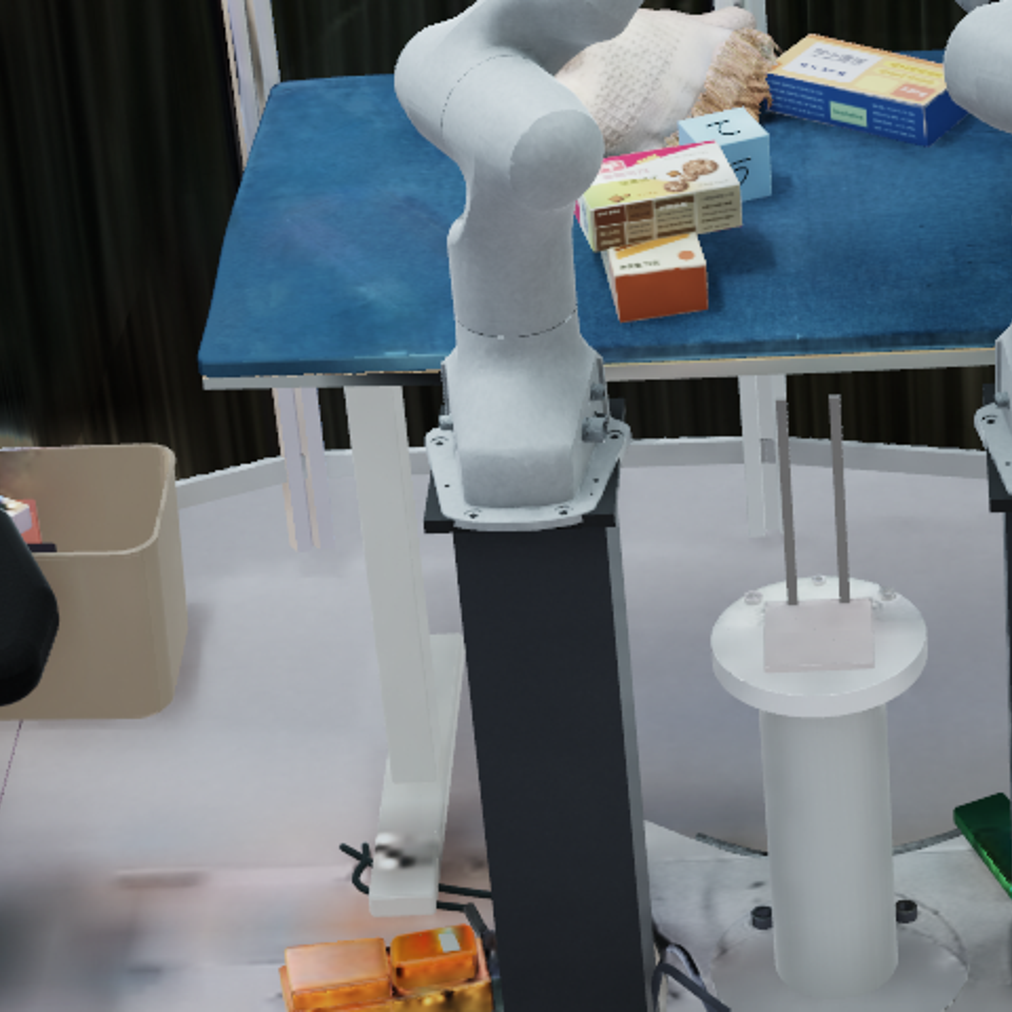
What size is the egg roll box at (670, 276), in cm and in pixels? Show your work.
Actual size ≈ 9.4 cm
Edges: (609, 287), (706, 270)
Apparent size = √((706 − 609)² + (287 − 270)²) = 98 px
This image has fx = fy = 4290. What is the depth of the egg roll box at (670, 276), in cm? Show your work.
Depth = focal length × actual size ÷ apparent size = 4290 × 9.4 ÷ 98 = 411.5 cm
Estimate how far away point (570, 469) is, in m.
3.793
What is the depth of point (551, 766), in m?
4.024
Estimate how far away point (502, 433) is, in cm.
378.9
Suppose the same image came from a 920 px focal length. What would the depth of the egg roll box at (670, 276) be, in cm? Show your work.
Depth = focal length × actual size ÷ apparent size = 920 × 9.4 ÷ 98 = 88.2 cm
